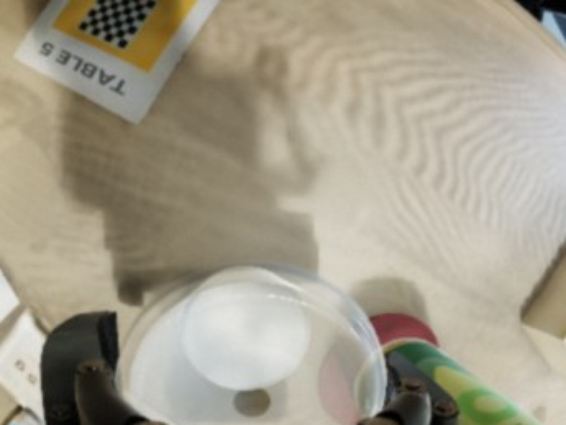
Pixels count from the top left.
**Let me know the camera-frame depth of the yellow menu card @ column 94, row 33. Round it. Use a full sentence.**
The distance between the lens and the yellow menu card @ column 94, row 33 is 0.21 meters.

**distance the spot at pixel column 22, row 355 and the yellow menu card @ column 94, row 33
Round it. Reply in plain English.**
Straight-line distance, the spot at pixel column 22, row 355 to the yellow menu card @ column 94, row 33: 0.23 meters.

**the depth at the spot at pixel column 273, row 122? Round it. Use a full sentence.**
The distance from the camera to the spot at pixel column 273, row 122 comes out to 0.23 meters.

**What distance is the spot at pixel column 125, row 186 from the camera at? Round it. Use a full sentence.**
The spot at pixel column 125, row 186 is at a depth of 0.22 meters.

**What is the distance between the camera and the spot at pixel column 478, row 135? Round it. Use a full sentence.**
The spot at pixel column 478, row 135 appears at a camera distance of 0.25 meters.

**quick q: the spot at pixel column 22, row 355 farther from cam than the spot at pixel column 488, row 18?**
no

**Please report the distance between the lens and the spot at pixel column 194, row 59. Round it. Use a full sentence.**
Relative to the camera, the spot at pixel column 194, row 59 sits at a depth of 0.22 meters.

